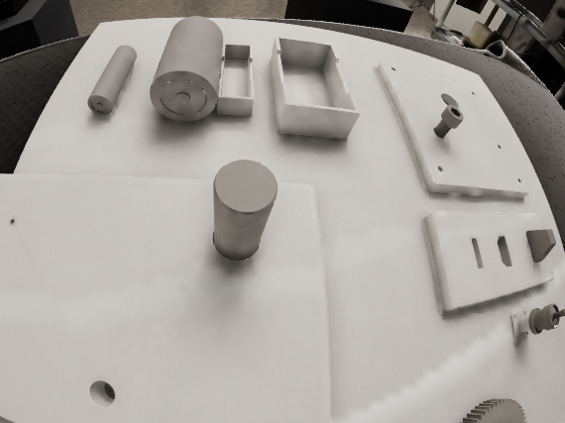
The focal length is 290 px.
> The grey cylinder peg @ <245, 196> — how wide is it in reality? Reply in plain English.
1.5 cm or so.
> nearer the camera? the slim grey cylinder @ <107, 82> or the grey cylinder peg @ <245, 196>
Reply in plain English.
The grey cylinder peg is nearer.
